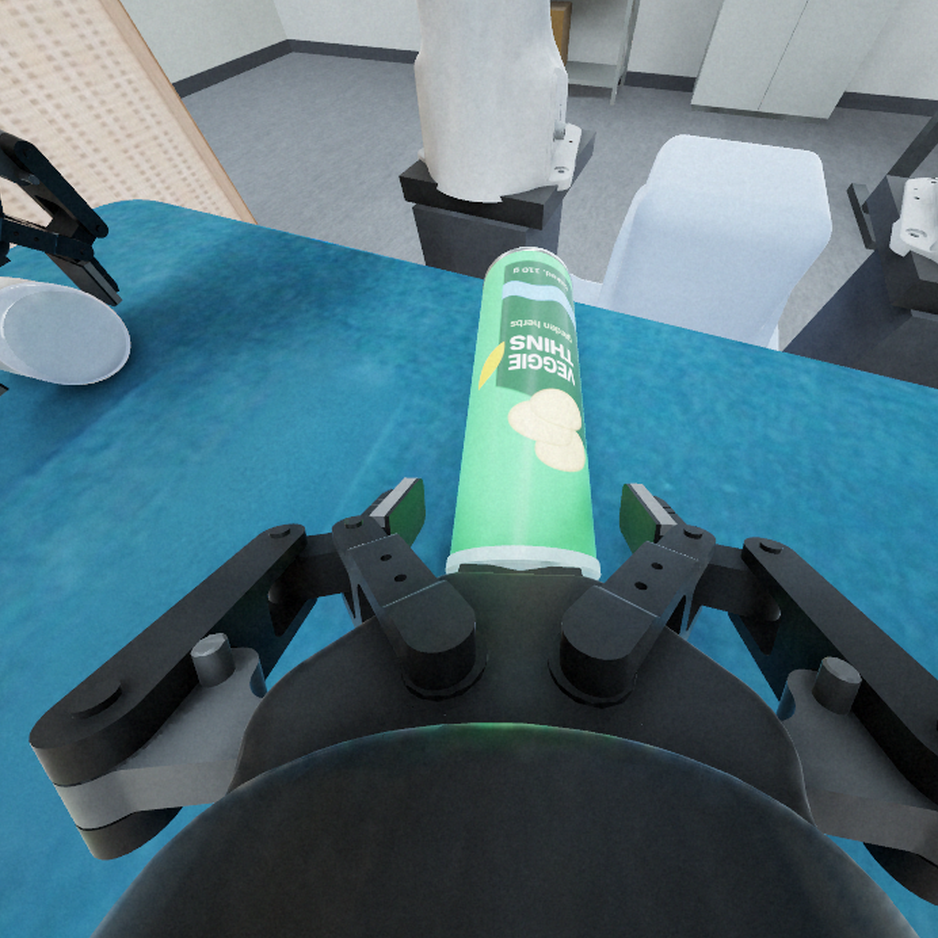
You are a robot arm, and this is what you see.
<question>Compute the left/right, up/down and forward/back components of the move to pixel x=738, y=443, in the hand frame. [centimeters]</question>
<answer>right 14 cm, up 0 cm, forward 8 cm</answer>
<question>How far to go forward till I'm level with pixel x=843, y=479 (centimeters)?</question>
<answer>roughly 6 cm</answer>
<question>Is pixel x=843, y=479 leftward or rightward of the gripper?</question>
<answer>right</answer>
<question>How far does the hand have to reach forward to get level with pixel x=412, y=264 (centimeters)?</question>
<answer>roughly 22 cm</answer>
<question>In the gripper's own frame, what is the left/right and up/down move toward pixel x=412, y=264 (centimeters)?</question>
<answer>left 11 cm, up 14 cm</answer>
